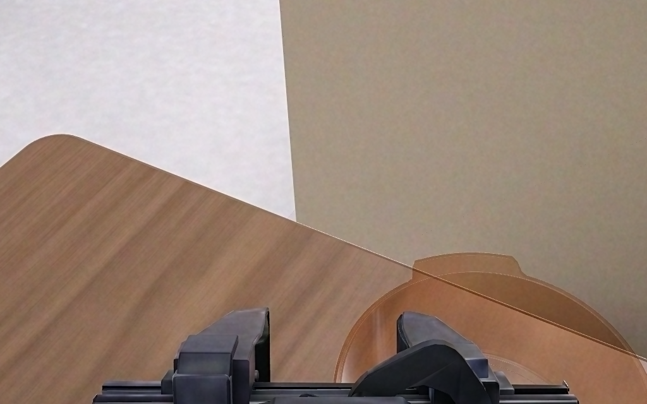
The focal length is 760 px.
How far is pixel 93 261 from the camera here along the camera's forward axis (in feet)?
0.948

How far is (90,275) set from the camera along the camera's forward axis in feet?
0.932

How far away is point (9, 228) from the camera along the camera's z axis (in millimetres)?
302

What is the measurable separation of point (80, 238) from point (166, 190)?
0.129 feet

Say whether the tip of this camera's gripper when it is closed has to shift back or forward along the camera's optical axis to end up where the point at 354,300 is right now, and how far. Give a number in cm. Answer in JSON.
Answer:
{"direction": "forward", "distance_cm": 6.9}

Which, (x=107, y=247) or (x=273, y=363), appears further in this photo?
(x=107, y=247)

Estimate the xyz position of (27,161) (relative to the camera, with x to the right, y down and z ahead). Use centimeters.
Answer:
(-12.8, -1.8, 32.9)

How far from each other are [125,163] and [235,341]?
18.4 centimetres

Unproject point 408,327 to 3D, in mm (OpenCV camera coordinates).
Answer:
(21, 31, 190)

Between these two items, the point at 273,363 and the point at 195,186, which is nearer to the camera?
the point at 273,363

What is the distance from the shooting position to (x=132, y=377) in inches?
9.98

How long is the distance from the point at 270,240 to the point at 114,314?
0.064 meters

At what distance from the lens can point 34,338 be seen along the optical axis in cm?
26.5

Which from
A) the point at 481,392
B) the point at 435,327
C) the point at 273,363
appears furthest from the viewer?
the point at 273,363

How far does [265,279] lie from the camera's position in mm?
281

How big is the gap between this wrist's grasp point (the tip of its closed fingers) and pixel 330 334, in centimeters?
6.0

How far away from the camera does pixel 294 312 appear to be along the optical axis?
0.270 metres

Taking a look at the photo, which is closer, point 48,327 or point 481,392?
point 481,392

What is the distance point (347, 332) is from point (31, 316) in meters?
0.112

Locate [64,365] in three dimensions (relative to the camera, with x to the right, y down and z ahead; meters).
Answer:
(-0.087, 0.055, 0.257)

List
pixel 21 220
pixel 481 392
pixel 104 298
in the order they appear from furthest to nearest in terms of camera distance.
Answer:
pixel 21 220
pixel 104 298
pixel 481 392

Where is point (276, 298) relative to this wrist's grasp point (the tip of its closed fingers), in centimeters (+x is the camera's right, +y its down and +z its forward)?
(-2.0, -0.3, 7.1)

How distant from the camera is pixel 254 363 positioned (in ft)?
0.547

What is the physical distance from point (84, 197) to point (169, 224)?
1.59 inches

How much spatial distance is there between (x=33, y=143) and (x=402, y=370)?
246 millimetres

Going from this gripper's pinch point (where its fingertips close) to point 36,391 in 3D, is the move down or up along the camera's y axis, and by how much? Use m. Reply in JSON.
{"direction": "down", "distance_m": 0.024}

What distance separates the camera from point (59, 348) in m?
0.262
